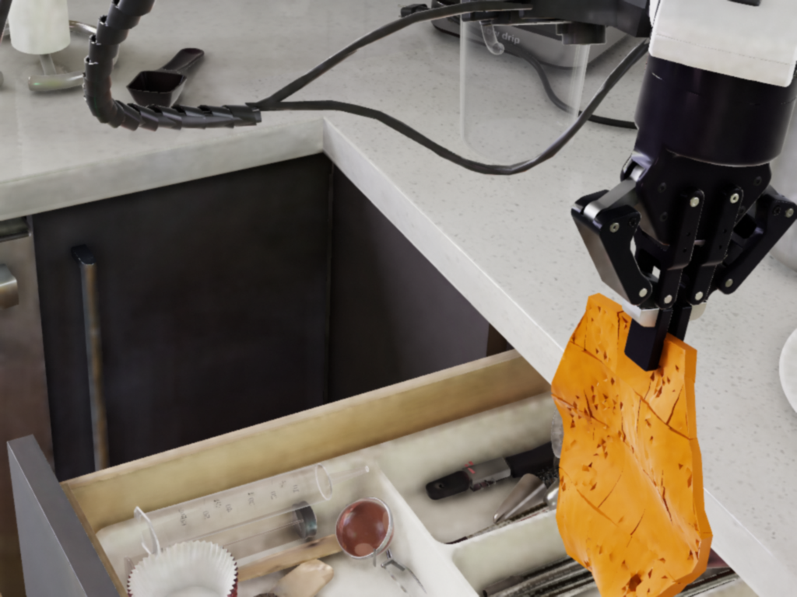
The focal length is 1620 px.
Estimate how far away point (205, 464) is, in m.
1.175
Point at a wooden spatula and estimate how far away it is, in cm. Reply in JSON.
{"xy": [261, 568], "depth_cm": 118.5}
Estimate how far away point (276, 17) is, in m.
1.614
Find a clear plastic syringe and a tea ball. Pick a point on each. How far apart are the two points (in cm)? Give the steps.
Clear plastic syringe: pixel (187, 523), depth ≈ 114.6 cm
Tea ball: pixel (359, 531), depth ≈ 118.1 cm
Offset in the image plane ≈ 12.1 cm
Depth offset = 118.1 - 114.6 = 3.5 cm
Straight-line distance = sqrt(offset in the image plane^2 + depth offset^2) = sqrt(12.1^2 + 3.5^2) = 12.6 cm
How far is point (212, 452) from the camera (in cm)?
117.2
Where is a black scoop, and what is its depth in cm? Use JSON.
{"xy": [140, 88], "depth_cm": 144.6}
